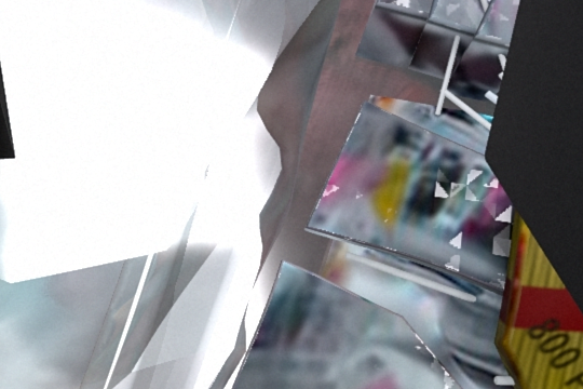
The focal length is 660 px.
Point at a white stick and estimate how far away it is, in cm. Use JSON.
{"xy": [462, 294], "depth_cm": 28.5}
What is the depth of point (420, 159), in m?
0.287
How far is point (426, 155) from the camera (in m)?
0.288
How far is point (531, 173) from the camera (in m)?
0.076
